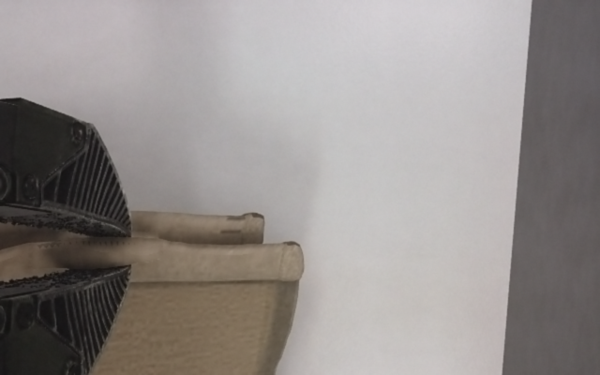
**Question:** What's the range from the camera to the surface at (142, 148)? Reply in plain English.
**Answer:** The image puts the surface at (142, 148) at a depth of 26.8 cm.

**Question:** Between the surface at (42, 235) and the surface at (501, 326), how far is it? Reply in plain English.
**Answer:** The estimated distance from the surface at (42, 235) to the surface at (501, 326) is 28.7 cm.

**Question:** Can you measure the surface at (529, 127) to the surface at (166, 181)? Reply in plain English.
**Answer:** From the surface at (529, 127) to the surface at (166, 181) it is 127.4 cm.

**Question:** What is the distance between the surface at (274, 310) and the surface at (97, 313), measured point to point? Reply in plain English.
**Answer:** As the crow flies, the surface at (274, 310) to the surface at (97, 313) is 10.3 cm.

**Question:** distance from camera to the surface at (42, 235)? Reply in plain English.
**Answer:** The surface at (42, 235) appears at a camera distance of 20.3 cm.

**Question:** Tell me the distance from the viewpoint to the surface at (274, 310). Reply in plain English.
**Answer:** The surface at (274, 310) has a depth from the camera of 25.5 cm.

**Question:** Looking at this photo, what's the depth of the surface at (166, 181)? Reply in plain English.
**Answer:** Looking through the camera, the surface at (166, 181) is about 27.5 cm away.

